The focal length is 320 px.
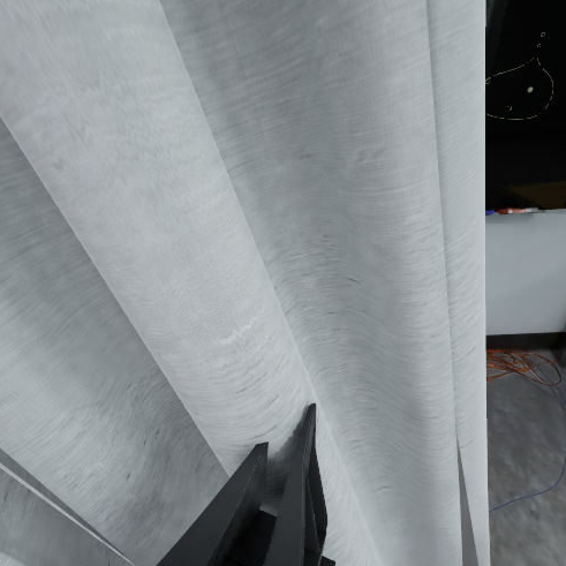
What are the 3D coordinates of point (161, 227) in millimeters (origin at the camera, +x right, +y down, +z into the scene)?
(-48, -22, 128)

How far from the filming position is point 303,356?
0.36 metres

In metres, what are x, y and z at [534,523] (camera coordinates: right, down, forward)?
(1.041, 0.999, 1.304)

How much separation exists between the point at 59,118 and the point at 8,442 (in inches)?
7.24

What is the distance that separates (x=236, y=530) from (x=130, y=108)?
20.6 centimetres

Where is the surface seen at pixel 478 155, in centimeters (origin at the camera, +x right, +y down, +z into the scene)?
(14.0, -9.1, 23.1)

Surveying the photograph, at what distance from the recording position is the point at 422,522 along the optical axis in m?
0.53

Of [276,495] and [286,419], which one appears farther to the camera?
[276,495]

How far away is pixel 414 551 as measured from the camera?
64.3cm

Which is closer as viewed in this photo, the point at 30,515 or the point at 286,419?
the point at 286,419

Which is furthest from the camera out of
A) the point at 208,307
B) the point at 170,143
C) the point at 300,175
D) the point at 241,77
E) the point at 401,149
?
the point at 300,175

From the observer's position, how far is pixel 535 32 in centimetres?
107.6

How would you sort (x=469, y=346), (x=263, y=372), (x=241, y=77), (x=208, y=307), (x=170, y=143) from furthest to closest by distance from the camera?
1. (x=469, y=346)
2. (x=241, y=77)
3. (x=263, y=372)
4. (x=208, y=307)
5. (x=170, y=143)

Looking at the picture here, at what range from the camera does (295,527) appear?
0.16 m

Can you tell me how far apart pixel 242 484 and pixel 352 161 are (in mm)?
209

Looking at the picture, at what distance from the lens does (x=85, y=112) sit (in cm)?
10.7

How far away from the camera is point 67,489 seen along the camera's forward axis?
208mm

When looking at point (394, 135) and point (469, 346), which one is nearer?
point (394, 135)

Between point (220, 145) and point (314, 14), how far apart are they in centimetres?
10.5

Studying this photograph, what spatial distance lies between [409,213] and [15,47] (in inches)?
8.12

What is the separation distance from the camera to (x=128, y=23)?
0.357 ft

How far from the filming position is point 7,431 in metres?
0.18

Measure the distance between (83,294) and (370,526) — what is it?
0.60 metres
